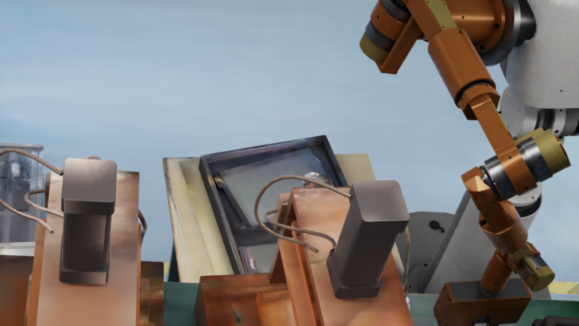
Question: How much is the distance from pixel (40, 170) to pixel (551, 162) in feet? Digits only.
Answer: 6.0

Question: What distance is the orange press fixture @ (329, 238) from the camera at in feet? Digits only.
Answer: 5.5

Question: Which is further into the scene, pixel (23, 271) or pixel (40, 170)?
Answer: pixel (40, 170)

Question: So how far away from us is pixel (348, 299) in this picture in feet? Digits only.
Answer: 5.3

